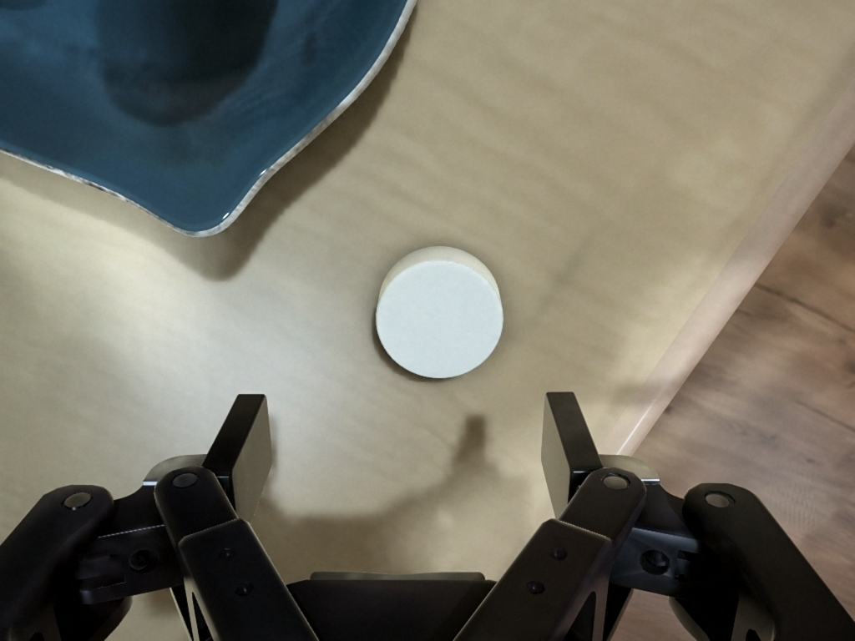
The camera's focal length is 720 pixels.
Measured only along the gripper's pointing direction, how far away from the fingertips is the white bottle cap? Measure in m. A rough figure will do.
0.06 m
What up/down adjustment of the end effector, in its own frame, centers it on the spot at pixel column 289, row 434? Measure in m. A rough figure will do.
Down: 0.05 m
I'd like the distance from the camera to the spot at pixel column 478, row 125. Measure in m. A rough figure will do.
0.24 m
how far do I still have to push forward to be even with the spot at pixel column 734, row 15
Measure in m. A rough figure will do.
0.07 m
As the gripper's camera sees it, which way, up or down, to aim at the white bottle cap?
Up
